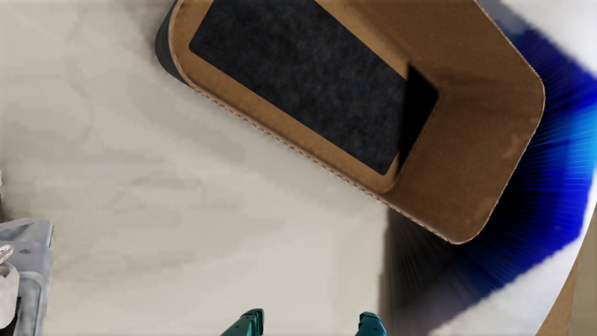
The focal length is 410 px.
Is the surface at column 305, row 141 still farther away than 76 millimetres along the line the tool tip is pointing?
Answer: Yes.
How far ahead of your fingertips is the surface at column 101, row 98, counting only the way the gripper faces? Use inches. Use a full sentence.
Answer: The forward distance from the fingertips along the gripper's axis to the surface at column 101, row 98 is 2.3 inches.
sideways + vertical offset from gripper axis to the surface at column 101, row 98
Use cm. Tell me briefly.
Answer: Go 11.6 centimetres left and 11.0 centimetres up.
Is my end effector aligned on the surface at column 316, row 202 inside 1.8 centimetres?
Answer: No.
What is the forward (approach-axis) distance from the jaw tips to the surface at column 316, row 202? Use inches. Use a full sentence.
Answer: Counting only the direction the gripper points, the surface at column 316, row 202 is ahead of the jaw tips by 5.4 inches.
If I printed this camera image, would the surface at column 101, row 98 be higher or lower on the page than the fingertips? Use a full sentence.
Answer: The surface at column 101, row 98 is higher in the camera image.
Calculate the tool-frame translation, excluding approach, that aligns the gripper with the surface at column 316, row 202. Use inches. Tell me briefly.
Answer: Move 0.8 inches right and 1.1 inches up.
